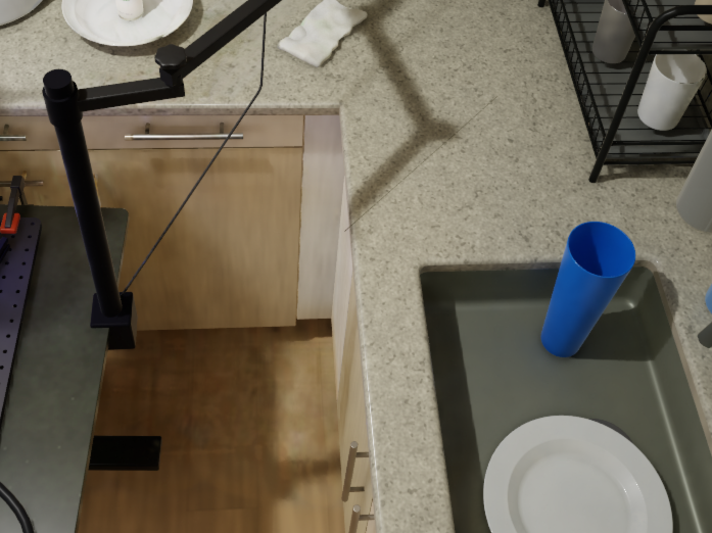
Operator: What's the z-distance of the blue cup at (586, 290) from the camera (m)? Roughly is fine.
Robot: Somewhere near 1.3 meters.
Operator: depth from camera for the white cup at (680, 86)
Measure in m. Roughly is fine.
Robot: I'd say 1.5 meters.
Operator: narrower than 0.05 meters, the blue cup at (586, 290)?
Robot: No
